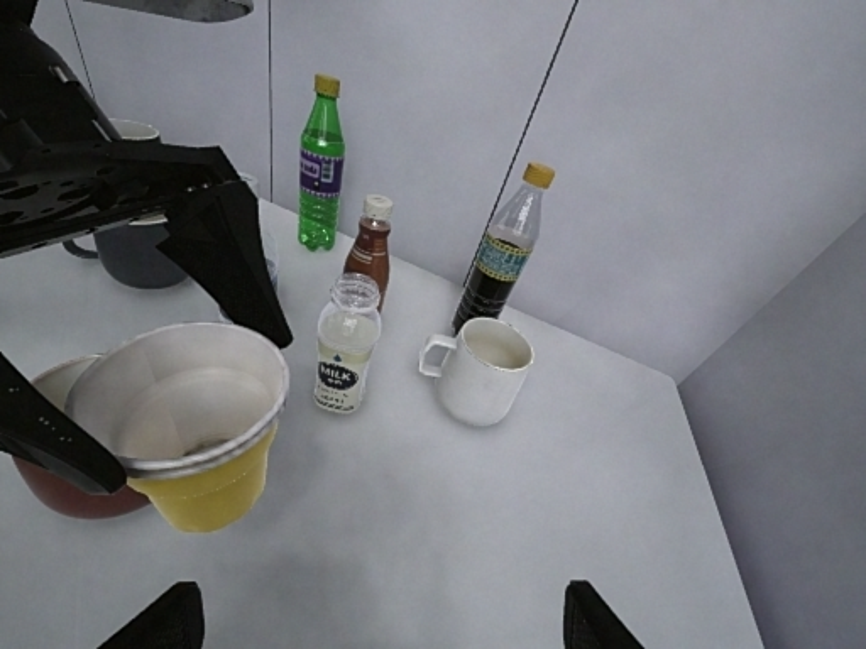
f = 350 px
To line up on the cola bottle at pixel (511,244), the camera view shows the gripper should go up.
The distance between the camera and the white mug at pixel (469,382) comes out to 14 inches.
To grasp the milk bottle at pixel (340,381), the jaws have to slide left.
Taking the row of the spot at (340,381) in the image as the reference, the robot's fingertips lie below it.
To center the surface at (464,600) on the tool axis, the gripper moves 1 inch to the right and 6 inches down.
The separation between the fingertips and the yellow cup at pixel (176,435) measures 6 inches.
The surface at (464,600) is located 8 inches from the end effector's fingertips.
